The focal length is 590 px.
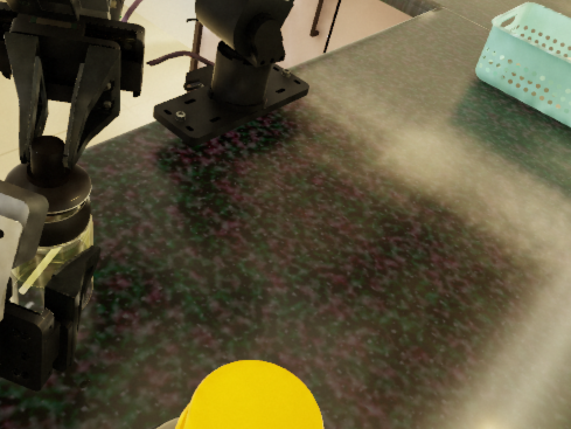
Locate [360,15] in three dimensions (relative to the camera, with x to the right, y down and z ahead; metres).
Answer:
(0.161, -0.431, 1.273)

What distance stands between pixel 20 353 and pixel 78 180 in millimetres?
116

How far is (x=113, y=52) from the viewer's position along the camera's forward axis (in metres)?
0.381

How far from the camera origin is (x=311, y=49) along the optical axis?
139.5cm

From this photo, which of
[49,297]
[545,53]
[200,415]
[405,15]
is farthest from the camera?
[405,15]

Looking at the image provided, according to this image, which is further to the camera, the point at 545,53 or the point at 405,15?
the point at 405,15

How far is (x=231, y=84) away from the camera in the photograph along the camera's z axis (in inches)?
24.65

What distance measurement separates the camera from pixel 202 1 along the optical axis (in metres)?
0.577

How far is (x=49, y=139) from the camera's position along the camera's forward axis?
0.372m

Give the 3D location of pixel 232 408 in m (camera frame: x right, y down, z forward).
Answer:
(-0.011, 0.040, 0.122)

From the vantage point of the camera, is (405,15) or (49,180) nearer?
(49,180)

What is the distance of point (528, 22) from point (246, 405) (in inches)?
39.58

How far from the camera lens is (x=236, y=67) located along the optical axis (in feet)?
2.006

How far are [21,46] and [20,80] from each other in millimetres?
23

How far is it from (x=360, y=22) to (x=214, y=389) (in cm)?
125.5

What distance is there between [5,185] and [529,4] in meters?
0.891

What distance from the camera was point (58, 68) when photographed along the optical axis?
1.338 ft

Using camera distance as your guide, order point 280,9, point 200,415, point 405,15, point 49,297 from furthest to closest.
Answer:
point 405,15 → point 280,9 → point 49,297 → point 200,415

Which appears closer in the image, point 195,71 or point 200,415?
point 200,415

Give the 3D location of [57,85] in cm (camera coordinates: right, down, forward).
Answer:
(-16.6, -9.3, 41.7)

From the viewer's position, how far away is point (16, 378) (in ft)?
1.200

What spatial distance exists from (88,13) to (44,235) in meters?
0.153

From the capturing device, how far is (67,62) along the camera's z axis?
0.403 metres
